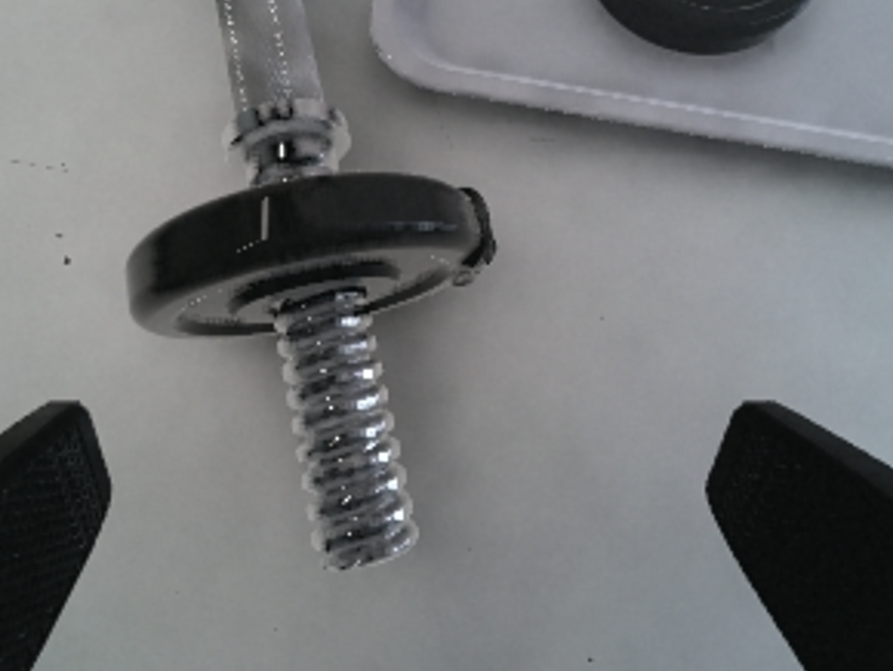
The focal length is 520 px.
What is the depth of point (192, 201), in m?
0.203
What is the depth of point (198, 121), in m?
0.212
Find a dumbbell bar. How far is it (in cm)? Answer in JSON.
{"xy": [287, 103], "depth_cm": 14.1}
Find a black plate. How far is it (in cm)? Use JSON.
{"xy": [318, 235], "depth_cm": 10.1}
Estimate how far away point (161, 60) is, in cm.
21.8
